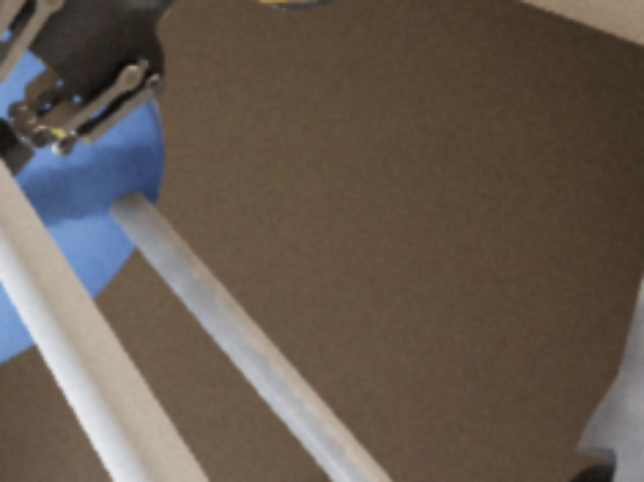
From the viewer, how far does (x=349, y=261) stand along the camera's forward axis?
2.03m

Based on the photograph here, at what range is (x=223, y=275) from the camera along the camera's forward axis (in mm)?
1865

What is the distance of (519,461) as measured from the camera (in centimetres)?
194.4

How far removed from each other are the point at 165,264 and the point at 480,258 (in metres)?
1.72

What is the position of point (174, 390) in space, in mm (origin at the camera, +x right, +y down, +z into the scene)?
(-280, 283, 1680)

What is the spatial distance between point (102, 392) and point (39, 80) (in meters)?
0.17

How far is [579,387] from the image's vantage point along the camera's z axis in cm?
212.0

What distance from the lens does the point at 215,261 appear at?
6.147ft

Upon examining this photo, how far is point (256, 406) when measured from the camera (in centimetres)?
174.0

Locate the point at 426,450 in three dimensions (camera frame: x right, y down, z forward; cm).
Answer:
(20.7, 42.7, 185.8)

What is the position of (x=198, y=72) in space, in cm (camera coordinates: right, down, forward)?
(-28.9, -38.4, 212.3)

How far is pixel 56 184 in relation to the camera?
1.693 feet

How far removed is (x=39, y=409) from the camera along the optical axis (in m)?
1.54

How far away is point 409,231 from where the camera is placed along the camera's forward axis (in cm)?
214.6
